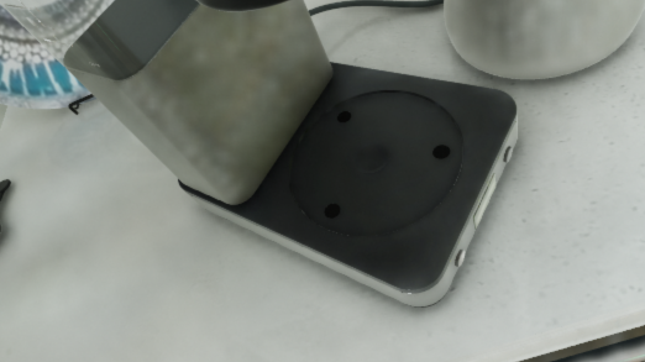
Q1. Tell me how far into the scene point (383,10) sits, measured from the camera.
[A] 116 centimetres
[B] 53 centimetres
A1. [B] 53 centimetres

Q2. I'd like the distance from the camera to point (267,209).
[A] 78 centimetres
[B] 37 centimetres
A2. [B] 37 centimetres

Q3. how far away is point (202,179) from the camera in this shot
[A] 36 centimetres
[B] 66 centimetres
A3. [A] 36 centimetres

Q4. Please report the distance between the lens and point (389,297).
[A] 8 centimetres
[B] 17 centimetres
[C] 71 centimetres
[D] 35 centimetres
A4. [D] 35 centimetres

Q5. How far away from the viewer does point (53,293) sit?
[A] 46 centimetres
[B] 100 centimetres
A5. [A] 46 centimetres

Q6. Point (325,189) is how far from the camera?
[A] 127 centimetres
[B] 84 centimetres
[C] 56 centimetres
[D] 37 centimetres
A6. [D] 37 centimetres

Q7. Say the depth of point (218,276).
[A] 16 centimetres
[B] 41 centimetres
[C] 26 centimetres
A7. [B] 41 centimetres

